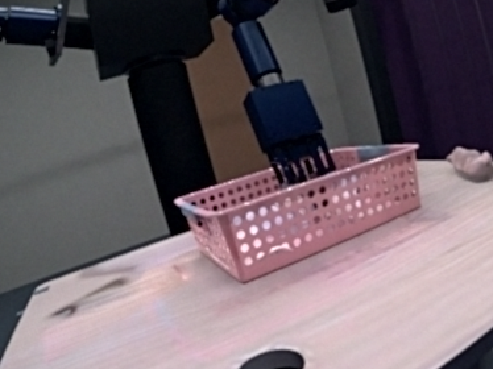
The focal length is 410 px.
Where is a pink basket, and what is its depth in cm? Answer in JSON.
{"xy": [335, 231], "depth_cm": 47.5}
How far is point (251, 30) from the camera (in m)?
0.54
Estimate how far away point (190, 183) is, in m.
0.96
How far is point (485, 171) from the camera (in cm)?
56.6
